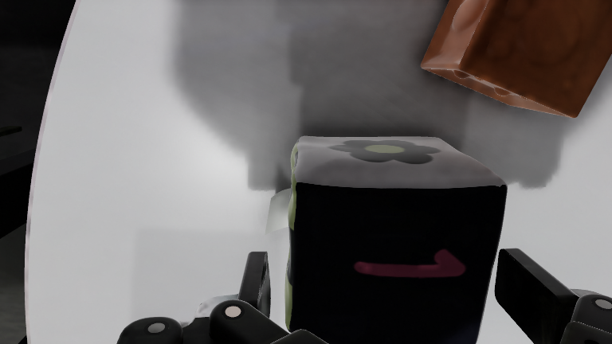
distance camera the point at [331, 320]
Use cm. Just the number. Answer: 16.2
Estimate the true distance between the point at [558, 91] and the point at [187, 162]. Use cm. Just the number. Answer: 17.4
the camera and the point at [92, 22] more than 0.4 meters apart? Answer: nope
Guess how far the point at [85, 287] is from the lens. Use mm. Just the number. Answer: 242
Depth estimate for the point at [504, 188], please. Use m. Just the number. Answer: 0.150
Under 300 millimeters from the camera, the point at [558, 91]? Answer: yep
